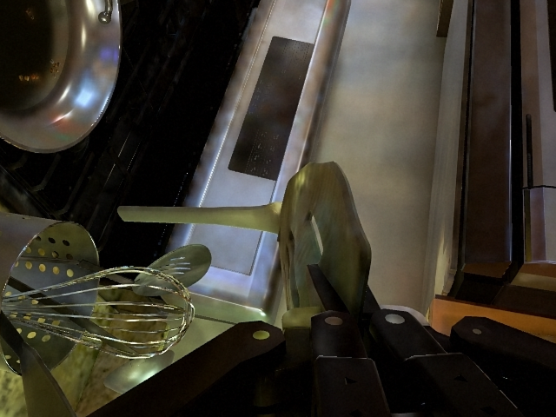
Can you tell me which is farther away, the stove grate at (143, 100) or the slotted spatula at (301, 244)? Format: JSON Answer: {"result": "stove grate"}
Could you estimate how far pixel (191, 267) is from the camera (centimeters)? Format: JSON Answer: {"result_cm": 51.3}
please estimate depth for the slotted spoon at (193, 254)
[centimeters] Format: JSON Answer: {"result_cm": 48.8}
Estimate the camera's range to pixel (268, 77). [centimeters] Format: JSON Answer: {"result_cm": 89.1}
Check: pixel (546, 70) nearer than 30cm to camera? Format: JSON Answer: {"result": false}
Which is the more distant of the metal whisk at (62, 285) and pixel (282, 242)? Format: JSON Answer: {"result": "metal whisk at (62, 285)"}
